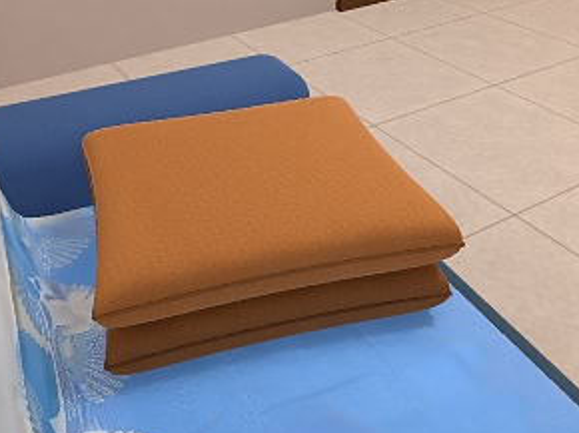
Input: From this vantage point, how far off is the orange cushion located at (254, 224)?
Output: 782 millimeters
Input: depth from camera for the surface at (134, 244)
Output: 745 millimeters
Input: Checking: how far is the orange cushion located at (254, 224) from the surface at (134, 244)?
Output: 158 millimeters
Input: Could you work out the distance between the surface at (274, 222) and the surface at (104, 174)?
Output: 285 millimeters
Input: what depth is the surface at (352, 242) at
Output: 795 millimeters
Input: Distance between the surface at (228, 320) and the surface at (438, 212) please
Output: 320 millimeters
